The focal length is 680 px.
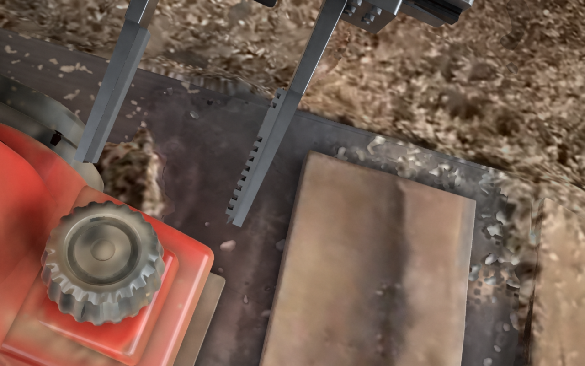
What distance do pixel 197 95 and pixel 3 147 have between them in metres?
0.155

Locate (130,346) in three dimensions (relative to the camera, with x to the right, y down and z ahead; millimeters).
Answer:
(-64, 64, 268)

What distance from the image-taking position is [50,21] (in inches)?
15.56

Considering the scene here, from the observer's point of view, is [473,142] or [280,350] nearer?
[280,350]

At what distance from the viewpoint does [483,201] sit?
1.289 feet

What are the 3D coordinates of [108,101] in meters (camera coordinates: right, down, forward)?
(-0.068, -0.030, 0.254)

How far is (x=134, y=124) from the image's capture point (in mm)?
365

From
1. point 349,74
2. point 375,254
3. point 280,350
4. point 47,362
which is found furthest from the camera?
point 349,74

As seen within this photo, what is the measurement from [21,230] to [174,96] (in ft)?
0.469

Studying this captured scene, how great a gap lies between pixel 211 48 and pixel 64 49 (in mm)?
85

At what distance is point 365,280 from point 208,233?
0.273ft

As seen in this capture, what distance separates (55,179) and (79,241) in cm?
4.7

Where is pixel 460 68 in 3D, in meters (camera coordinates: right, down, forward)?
(0.112, -0.076, 0.454)

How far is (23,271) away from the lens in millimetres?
260

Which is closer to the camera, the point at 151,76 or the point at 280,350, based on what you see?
the point at 280,350

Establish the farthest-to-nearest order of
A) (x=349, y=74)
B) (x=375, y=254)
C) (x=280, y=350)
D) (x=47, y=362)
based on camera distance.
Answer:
1. (x=349, y=74)
2. (x=375, y=254)
3. (x=280, y=350)
4. (x=47, y=362)

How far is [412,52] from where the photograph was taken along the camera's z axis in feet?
1.477

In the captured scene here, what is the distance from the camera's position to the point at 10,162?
24.3cm

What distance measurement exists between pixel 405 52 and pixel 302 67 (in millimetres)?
209

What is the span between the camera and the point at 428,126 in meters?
0.426

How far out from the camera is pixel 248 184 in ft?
0.852

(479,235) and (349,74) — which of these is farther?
(349,74)

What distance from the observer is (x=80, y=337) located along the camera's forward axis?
264 millimetres
